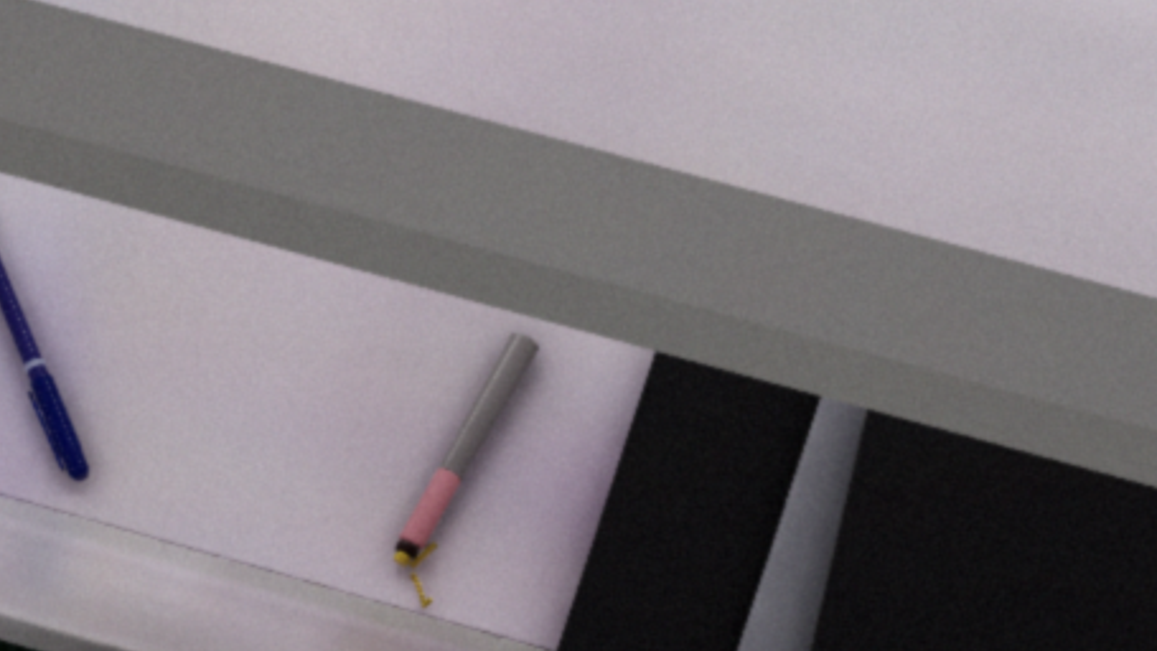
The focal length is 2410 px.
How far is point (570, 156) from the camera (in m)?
0.440
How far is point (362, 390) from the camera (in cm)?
105.6
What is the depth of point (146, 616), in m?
1.012
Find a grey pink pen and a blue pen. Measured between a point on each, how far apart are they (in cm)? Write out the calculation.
Grey pink pen: at (413, 532), depth ≈ 101.8 cm
Blue pen: at (36, 370), depth ≈ 104.4 cm
Gap across the image ≈ 17.9 cm
Depth gap = 104.4 - 101.8 = 2.6 cm
Distance = √(gap across the image² + depth gap²) = √(17.9² + 2.6²) = 18.1 cm
